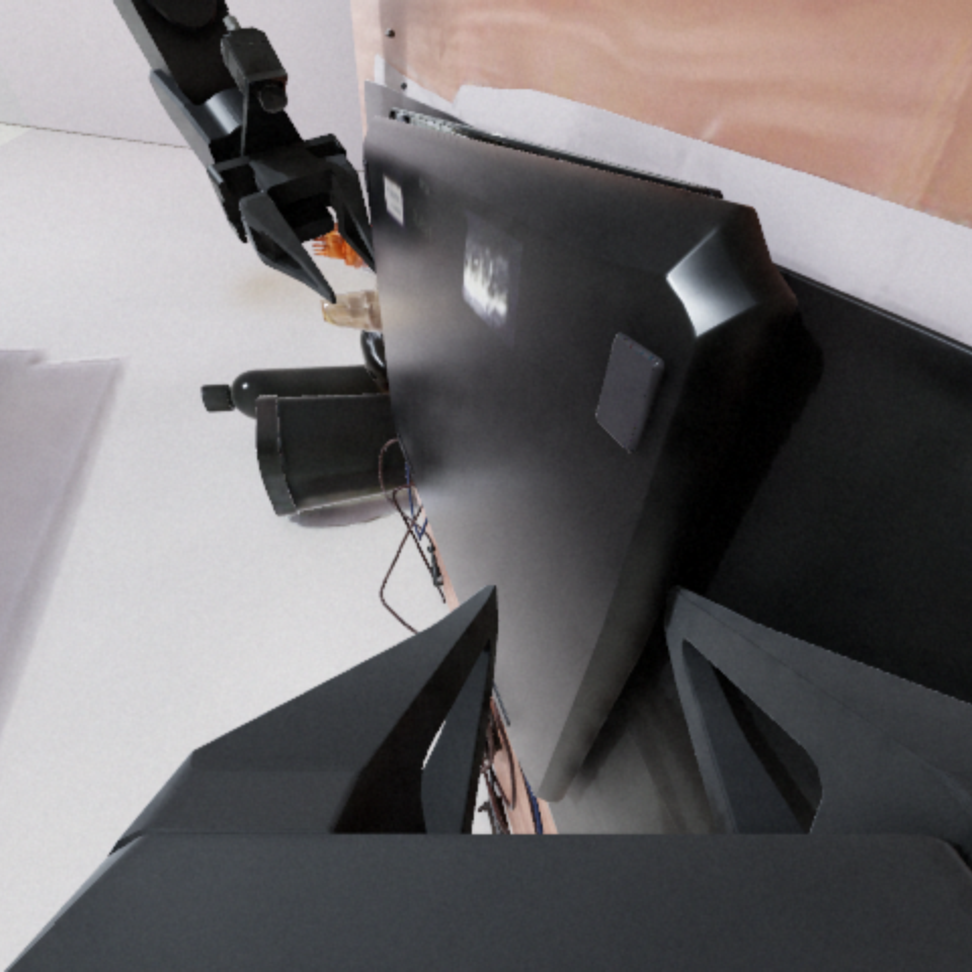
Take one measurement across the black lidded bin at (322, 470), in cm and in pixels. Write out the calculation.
Physical size ≈ 16.2 cm
Edges: (325, 397), (327, 506)
Apparent size = √((327 − 325)² + (506 − 397)²) = 109 px
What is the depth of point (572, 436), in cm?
10.7
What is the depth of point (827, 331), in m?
0.070
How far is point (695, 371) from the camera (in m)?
0.070
